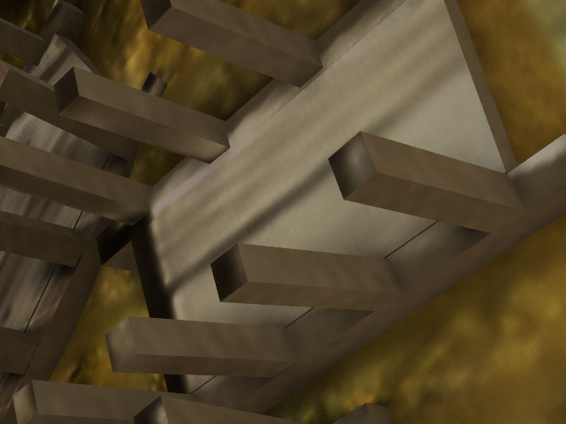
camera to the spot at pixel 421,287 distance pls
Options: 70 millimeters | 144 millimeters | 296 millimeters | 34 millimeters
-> 296 millimeters
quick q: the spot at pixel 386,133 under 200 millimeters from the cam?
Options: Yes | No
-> No
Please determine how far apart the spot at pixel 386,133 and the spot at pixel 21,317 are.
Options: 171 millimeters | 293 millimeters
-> 171 millimeters
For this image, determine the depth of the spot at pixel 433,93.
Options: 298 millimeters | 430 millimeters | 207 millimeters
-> 298 millimeters
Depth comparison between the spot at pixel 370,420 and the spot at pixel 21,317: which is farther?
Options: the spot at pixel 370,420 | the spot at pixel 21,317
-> the spot at pixel 21,317
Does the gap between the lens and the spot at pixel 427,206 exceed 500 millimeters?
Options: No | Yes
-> No
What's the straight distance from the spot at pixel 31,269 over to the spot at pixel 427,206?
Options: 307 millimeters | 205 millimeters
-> 205 millimeters
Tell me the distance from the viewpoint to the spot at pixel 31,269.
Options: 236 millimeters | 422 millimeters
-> 422 millimeters
